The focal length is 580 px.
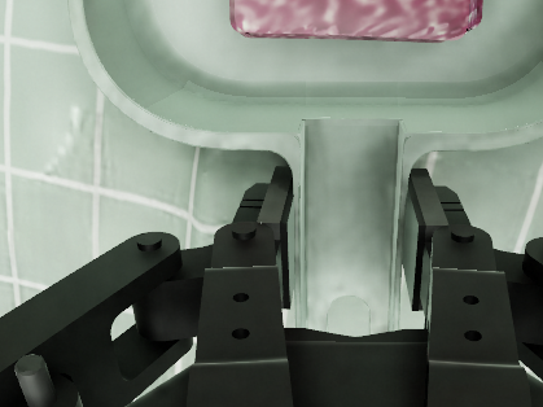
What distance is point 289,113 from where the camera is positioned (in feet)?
0.483

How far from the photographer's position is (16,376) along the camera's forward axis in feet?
0.266

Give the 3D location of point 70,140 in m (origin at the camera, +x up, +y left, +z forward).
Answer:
(0.021, 0.071, 0.195)

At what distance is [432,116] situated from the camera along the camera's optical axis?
0.141m

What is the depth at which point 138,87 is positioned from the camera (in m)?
0.140

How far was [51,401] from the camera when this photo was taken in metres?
0.082

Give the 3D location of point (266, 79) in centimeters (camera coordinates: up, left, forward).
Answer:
(3.4, 0.2, 15.7)

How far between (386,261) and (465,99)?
0.161 feet

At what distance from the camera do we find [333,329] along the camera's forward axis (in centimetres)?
21.2

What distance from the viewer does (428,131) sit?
0.128m

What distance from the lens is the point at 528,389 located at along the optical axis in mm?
61

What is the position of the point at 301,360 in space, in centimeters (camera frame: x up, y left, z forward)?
(-2.3, -0.4, 8.2)

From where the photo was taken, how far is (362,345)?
0.085 meters
